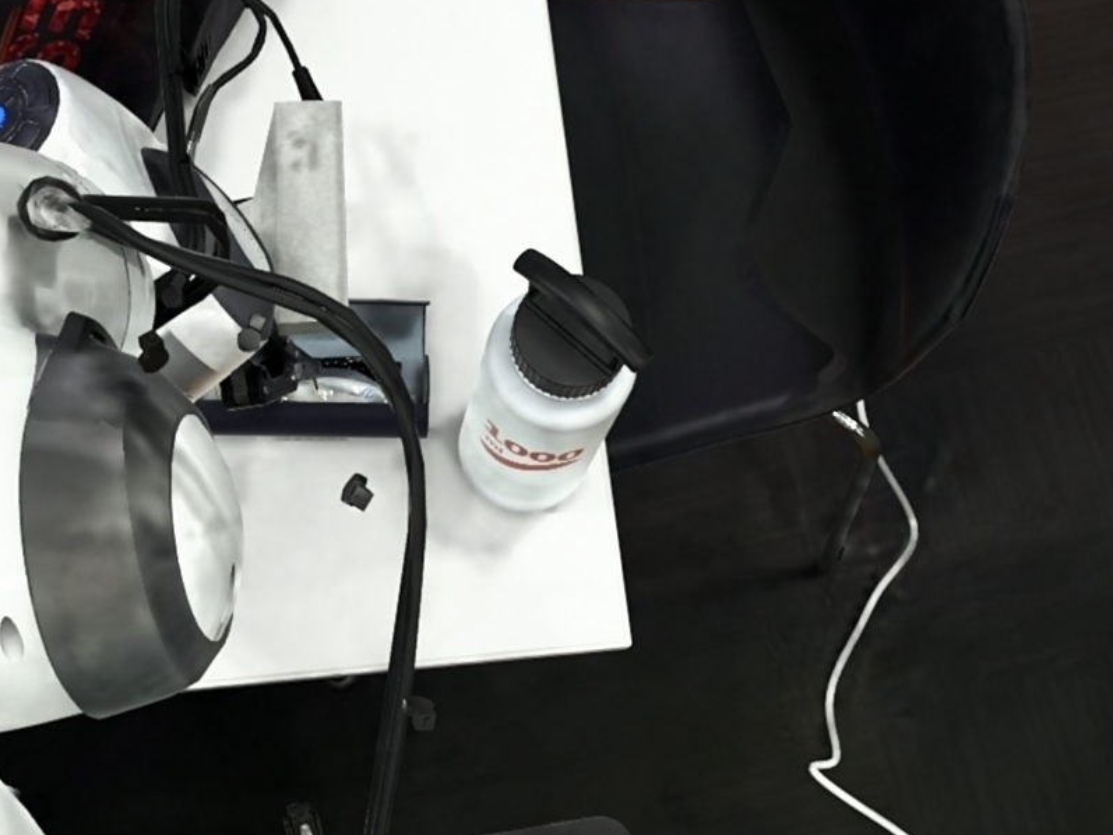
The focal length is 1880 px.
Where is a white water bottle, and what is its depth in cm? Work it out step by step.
Position in the image: (516, 450)
Edge pixels: (476, 378), (600, 446)
Size in the image = sqrt((600 - 476)^2 + (446 - 378)^2) = 141 px
True size: about 9.2 cm
Distance = focal length * true size / size in the image = 1880 * 9.2 / 141 = 122.7 cm
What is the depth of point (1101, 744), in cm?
207.1
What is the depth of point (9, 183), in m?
0.606
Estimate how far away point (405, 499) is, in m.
1.279
